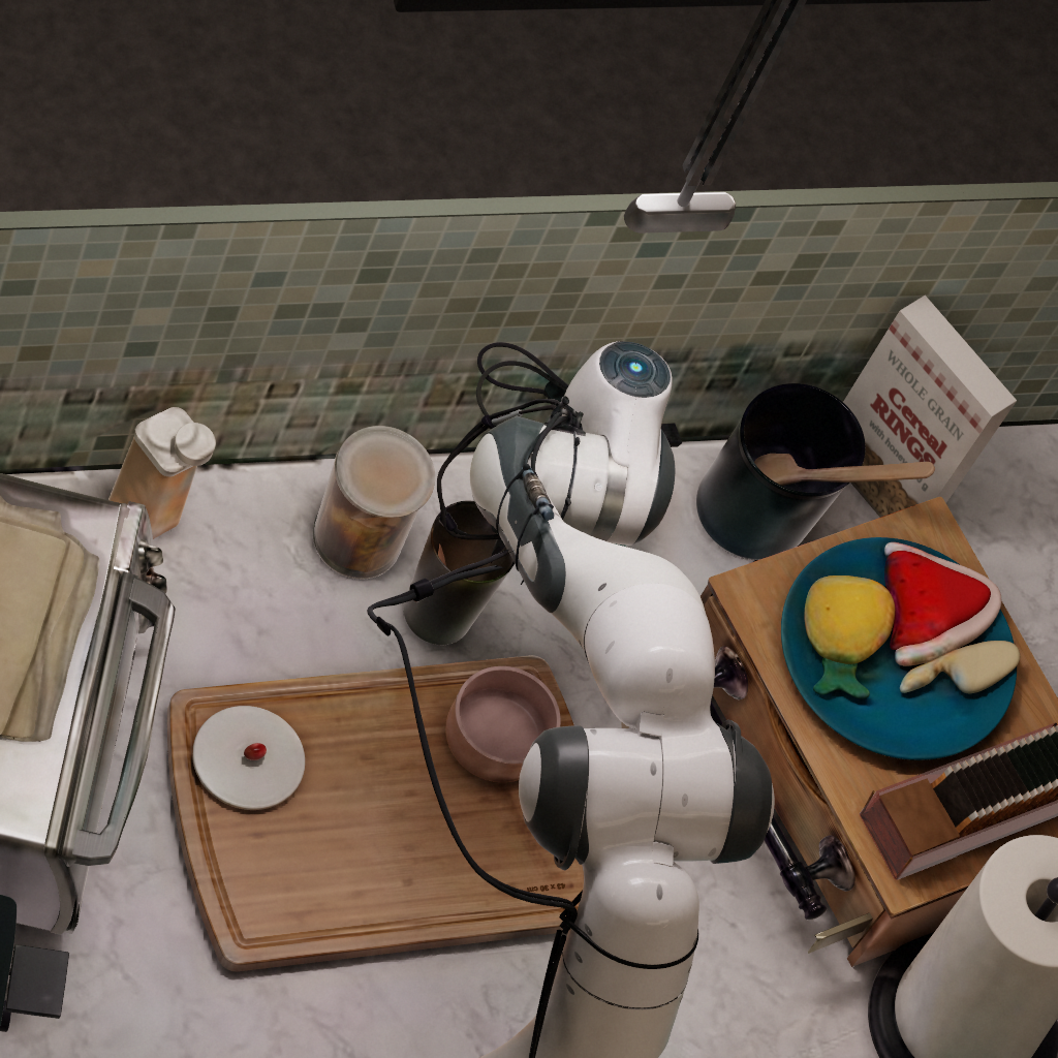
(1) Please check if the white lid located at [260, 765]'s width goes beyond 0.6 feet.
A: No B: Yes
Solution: A
